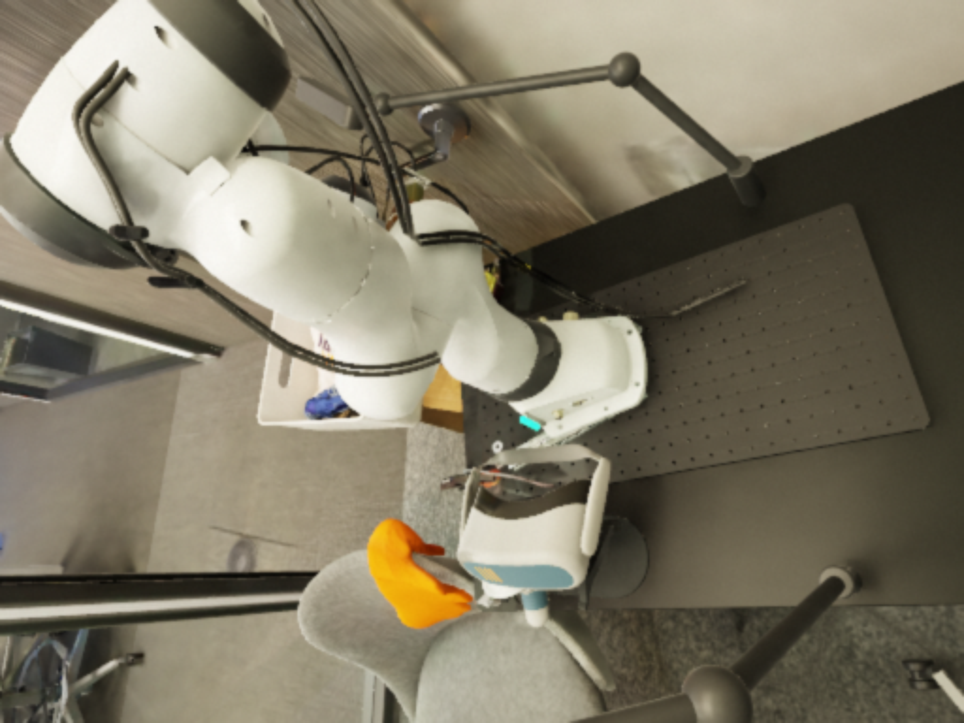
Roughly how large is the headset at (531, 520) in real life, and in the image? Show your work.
True size ≈ 18.5 cm
Edge pixels: (523, 589), (541, 446)
Size in the image = √((541 − 523)² + (589 − 446)²) = 144 px
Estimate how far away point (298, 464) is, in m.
2.505
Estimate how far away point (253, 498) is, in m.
2.623
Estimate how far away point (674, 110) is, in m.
0.754
